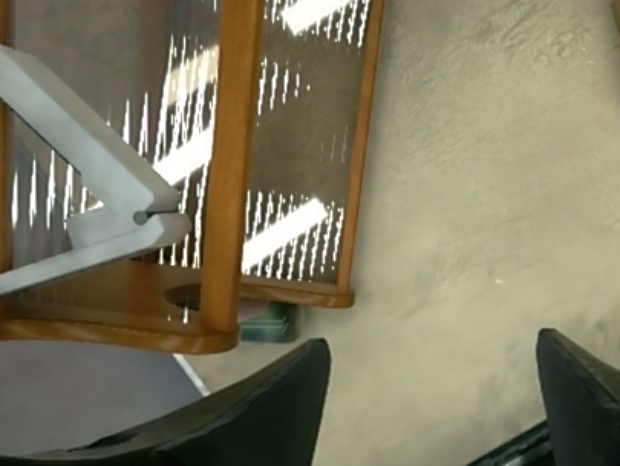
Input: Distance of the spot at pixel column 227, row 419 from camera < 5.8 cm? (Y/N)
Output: N
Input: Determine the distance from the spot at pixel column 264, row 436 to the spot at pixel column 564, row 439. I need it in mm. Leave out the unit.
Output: 72
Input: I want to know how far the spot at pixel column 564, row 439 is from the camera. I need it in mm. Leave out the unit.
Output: 102
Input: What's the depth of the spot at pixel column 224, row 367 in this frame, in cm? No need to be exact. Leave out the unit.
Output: 49
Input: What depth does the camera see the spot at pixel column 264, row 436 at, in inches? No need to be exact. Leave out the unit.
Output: 4
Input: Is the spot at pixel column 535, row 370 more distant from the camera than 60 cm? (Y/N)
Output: N
